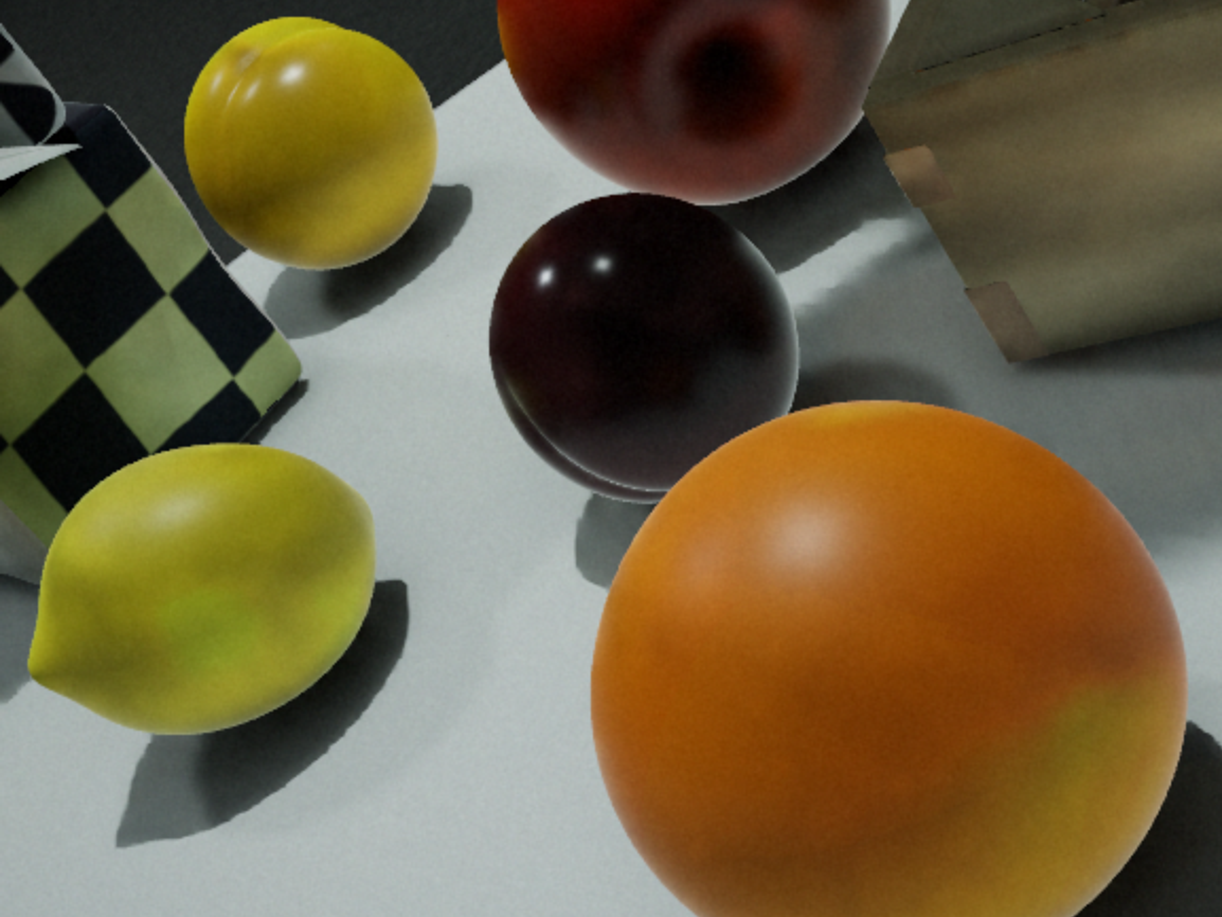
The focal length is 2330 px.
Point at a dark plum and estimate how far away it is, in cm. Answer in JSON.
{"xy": [630, 344], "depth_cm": 37.1}
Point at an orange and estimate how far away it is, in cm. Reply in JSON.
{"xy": [920, 606], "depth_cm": 25.2}
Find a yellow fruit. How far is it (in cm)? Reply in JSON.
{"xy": [303, 147], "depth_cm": 52.0}
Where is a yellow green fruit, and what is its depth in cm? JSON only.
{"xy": [162, 587], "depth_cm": 39.3}
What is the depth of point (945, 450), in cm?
26.7
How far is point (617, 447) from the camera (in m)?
0.377
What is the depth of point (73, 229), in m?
0.484
